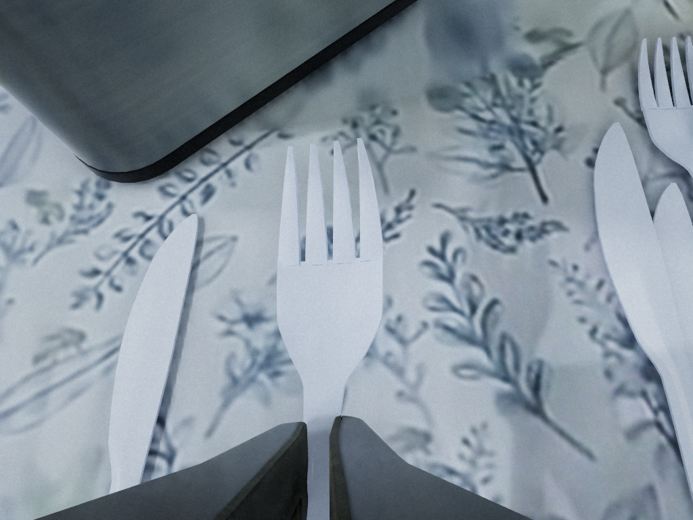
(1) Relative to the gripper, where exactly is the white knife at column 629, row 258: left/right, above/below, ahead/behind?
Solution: Right: 9.5 cm, up: 2.0 cm, forward: 7.5 cm.
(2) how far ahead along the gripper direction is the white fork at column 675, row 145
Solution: 9.6 cm.
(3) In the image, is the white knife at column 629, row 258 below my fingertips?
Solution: No.
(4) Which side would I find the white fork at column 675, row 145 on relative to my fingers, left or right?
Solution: Right.
